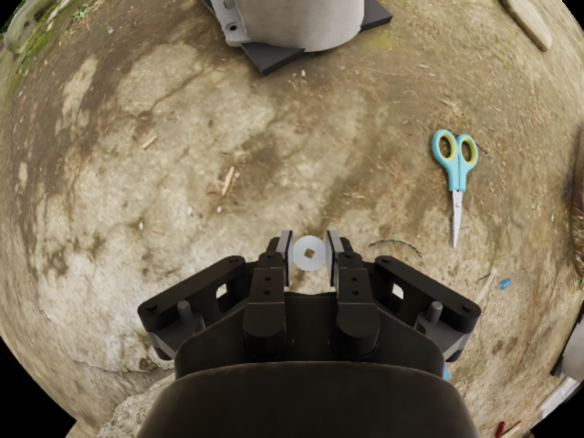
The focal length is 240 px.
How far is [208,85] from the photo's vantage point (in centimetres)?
21.5

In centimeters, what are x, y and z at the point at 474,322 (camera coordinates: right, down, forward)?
(6.5, 3.7, 6.2)

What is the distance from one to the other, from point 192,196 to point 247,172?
0.201 feet

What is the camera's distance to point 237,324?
7.2cm

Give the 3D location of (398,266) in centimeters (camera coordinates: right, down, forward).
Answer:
(5.0, 2.2, 10.3)

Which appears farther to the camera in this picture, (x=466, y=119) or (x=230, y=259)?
(x=466, y=119)

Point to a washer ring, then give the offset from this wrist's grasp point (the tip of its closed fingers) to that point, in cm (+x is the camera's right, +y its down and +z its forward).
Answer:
(298, 253), offset (-0.7, 0.5, 0.7)

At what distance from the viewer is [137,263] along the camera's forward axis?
0.750 ft

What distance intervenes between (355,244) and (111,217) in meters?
0.274

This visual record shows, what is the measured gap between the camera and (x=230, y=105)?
0.216 meters

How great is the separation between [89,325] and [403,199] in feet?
1.454

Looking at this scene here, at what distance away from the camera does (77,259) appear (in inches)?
9.22

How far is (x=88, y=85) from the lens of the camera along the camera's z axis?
222 mm

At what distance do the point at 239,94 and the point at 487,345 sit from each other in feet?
1.427

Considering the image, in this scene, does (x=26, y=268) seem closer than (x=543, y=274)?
No

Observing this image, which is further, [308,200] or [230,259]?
[308,200]

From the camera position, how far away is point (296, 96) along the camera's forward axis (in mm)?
212

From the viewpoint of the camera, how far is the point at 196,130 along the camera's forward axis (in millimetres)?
218
